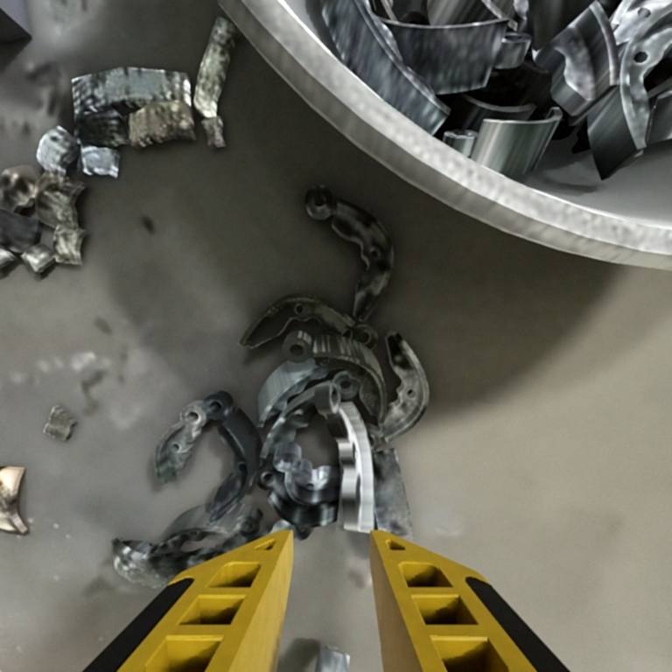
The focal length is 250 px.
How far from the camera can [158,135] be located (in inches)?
5.94

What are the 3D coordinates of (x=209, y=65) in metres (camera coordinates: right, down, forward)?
(-0.076, -0.163, 0.148)

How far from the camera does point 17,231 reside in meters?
0.16

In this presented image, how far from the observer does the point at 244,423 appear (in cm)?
16.6

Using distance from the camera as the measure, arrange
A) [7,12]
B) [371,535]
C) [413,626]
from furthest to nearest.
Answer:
[7,12]
[371,535]
[413,626]

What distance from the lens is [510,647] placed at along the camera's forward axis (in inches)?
1.82

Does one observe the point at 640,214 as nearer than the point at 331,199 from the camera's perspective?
Yes

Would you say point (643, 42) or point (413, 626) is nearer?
point (413, 626)

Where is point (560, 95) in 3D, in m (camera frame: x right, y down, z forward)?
(0.109, -0.117, 0.120)

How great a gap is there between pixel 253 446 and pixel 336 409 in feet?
0.22

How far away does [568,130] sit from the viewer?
0.14m

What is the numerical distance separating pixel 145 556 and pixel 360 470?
0.15 metres

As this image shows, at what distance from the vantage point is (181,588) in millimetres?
61

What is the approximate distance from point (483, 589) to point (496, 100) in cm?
21.1

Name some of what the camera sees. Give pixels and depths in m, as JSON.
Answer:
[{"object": "curved machine component", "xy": [323, 489], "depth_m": 0.162}, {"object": "curved metal bracket", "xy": [357, 456], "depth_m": 0.153}, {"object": "curved metal plate", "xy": [484, 46], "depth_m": 0.110}]

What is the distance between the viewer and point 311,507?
0.16 m

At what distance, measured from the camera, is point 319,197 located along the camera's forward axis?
0.15 metres

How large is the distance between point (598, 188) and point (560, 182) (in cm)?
1.9
